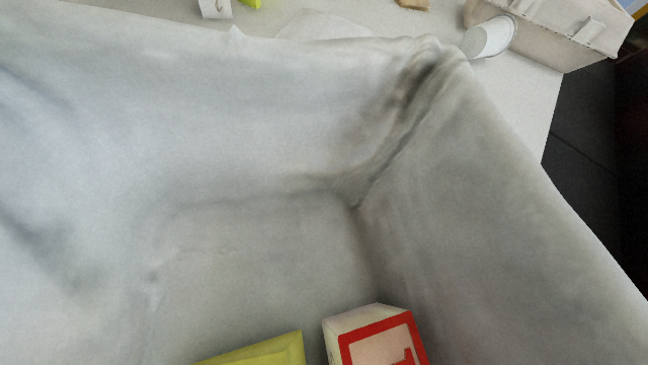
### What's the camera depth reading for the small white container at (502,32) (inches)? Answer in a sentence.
I'd estimate 9.6 inches.

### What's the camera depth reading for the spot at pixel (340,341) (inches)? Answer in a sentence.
I'd estimate 2.5 inches.

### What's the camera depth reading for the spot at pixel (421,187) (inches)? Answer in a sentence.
I'd estimate 3.0 inches.

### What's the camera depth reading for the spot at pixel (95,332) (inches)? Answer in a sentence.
I'd estimate 2.5 inches.

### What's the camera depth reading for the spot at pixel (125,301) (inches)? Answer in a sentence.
I'd estimate 2.9 inches.

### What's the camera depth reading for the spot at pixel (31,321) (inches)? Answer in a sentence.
I'd estimate 2.0 inches.

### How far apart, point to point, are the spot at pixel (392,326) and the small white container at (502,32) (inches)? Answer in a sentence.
I'd say 14.4 inches.

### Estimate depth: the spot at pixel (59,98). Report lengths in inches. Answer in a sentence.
The camera is 2.1 inches from the spot at pixel (59,98).

